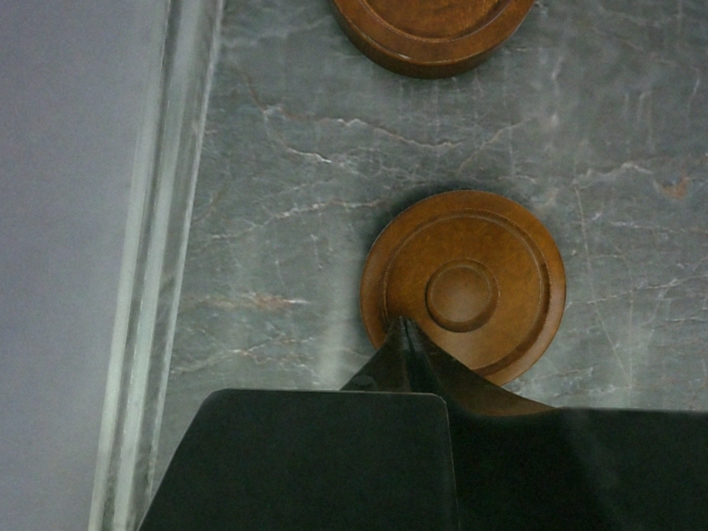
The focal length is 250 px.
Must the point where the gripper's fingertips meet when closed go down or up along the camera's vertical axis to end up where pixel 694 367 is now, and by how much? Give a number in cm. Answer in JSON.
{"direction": "down", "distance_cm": 3.9}

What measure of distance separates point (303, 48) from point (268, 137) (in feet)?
0.158

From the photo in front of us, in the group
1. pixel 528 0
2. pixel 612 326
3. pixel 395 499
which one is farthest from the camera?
pixel 612 326

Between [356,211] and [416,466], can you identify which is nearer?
[416,466]

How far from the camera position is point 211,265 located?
150 mm

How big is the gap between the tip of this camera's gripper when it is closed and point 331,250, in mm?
52

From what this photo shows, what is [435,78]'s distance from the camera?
0.418ft

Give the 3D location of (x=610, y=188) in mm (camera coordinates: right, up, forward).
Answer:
(145, 43, 126)

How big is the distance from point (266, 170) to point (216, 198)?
3.1 centimetres

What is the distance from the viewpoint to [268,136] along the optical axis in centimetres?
14.0

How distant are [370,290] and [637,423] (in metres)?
0.114

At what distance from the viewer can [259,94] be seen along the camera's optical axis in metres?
0.138

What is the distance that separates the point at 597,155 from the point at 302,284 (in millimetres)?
180

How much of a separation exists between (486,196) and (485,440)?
0.116 meters

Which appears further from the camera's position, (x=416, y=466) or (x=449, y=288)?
(x=449, y=288)

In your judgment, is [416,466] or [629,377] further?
[629,377]

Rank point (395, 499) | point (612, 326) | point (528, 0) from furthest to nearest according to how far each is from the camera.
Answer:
point (612, 326)
point (528, 0)
point (395, 499)

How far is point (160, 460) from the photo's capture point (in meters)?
0.166

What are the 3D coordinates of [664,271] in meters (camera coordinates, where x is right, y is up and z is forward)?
(0.183, -0.004, 0.128)

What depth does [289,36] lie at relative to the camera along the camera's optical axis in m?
0.134

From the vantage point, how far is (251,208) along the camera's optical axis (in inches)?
5.70

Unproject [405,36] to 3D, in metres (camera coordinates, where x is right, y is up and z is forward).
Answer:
(0.025, 0.107, 0.116)

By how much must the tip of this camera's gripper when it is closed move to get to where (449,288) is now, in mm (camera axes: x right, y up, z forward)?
(29, 12, 8)

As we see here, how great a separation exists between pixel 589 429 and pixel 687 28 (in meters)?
0.234

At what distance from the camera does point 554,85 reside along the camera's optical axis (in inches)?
4.87

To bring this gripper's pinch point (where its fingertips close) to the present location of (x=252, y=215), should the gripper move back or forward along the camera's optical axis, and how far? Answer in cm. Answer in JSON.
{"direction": "forward", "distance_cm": 2.0}

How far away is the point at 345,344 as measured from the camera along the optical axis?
0.149 m
